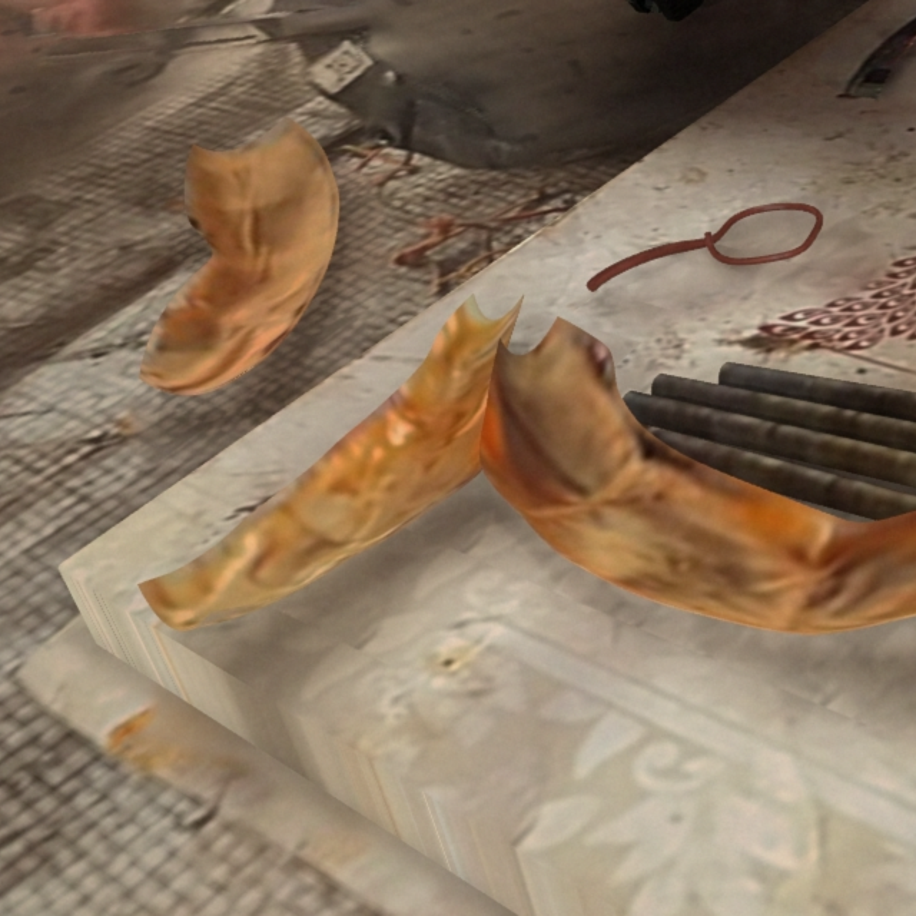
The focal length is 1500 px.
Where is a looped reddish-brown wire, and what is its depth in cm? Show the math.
Position in the image: (796, 206)
Edge pixels: (628, 256), (822, 224)
Size in the image = √((822 - 628)² + (256 - 224)²) = 197 px
Actual size ≈ 3.1 cm
Depth = focal length × actual size / size in the image = 1500 × 3.1 / 197 = 23.6 cm
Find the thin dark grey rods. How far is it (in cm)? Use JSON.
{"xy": [760, 434], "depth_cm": 19.4}
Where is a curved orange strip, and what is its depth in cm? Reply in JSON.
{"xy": [566, 480], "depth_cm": 19.5}
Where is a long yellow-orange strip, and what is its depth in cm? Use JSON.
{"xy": [441, 415], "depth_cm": 21.0}
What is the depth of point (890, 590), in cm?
16.9
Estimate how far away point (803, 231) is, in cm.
24.0
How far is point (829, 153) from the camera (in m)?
0.260
